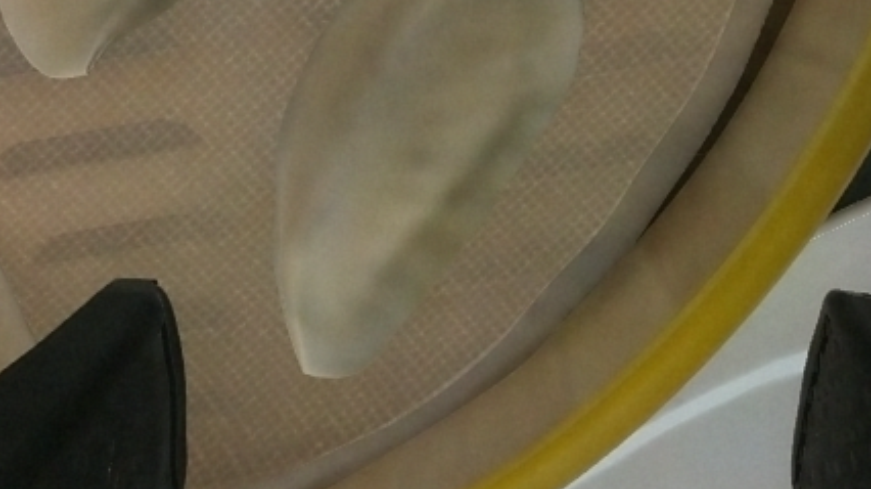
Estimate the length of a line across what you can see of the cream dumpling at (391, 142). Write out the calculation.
Real span ~ 3.2 cm
Edge pixels: (296, 80), (492, 209)
Span in the image = sqrt((492 - 296)**2 + (209 - 80)**2) = 235 px
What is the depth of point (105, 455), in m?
0.098
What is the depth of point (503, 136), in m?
0.174
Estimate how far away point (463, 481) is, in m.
0.157
